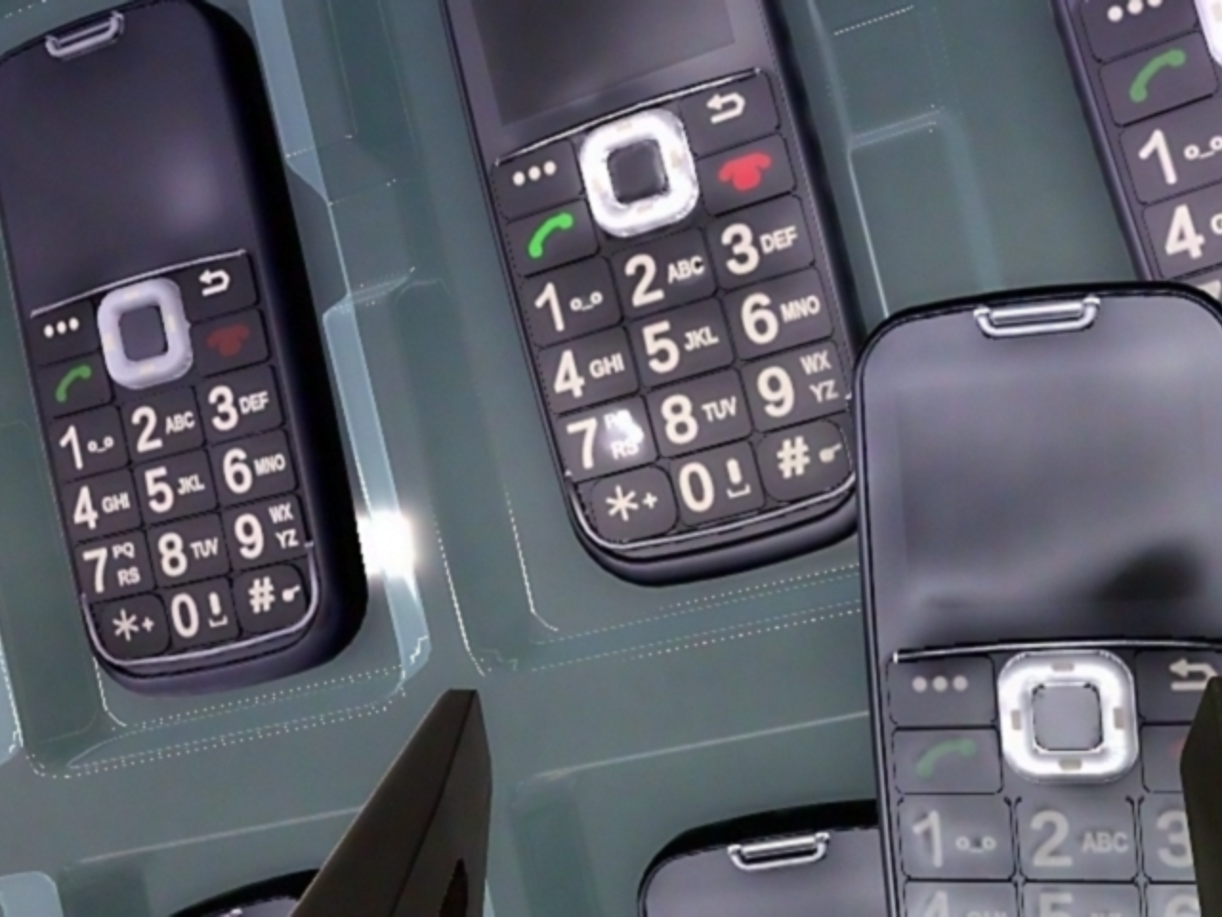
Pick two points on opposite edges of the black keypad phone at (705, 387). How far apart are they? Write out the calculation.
Actual size ≈ 7.8 cm
Edge pixels: (629, 80), (751, 570)
Apparent size = sqrt((751 - 629)^2 + (570 - 80)^2) = 505 px
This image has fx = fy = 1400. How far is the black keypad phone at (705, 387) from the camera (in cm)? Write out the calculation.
Depth = focal length * actual size / apparent size = 1400 * 7.8 / 505 = 21.6 cm
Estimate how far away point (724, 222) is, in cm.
21.2
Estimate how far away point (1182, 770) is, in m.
0.14
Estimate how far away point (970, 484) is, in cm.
18.9
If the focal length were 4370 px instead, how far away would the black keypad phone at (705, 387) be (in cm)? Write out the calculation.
Depth = focal length * actual size / apparent size = 4370 * 7.8 / 505 = 67.5 cm
